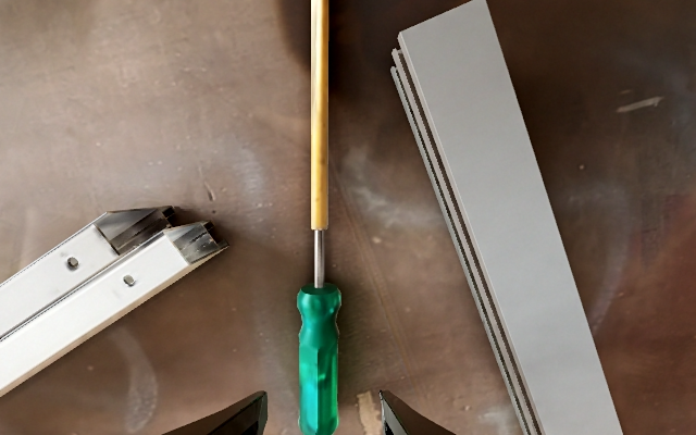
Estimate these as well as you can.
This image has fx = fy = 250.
(1) Work out how far the surface at (75,260) is from the camera's viewpoint. Report lengths in inches.
Solution: The surface at (75,260) appears at a camera distance of 5.4 inches.
(2) Please determine how far apart the green screwdriver at (319,370) and the long white profile at (139,226) are. Report lengths in inches.
Solution: distance from the green screwdriver at (319,370) to the long white profile at (139,226) is roughly 5.2 inches
(3) Need to know if the surface at (422,345) is further from the camera than the long white profile at (139,226).
Solution: Yes
(4) Determine whether the green screwdriver at (319,370) or the surface at (65,394) is closer to the camera.
Solution: Comparing how far the green screwdriver at (319,370) and the surface at (65,394) are from the camera, the nearer is the green screwdriver at (319,370).
(5) Estimate depth: the surface at (588,362). Report lengths in inches.
Solution: The surface at (588,362) is at a depth of 5.2 inches.
(6) Guess how far the surface at (213,75) is from the lens. Report lengths in inches.
Solution: In camera coordinates, the surface at (213,75) has a depth of 5.7 inches.
(7) Along the viewing direction, how far away is the surface at (283,149)? Report lengths in inches.
Solution: Looking through the camera, the surface at (283,149) is about 5.9 inches away.
(8) Tell me the distance from the camera to the surface at (244,86). Report lengths in inches.
Solution: In this image, the depth of the surface at (244,86) is roughly 5.7 inches.
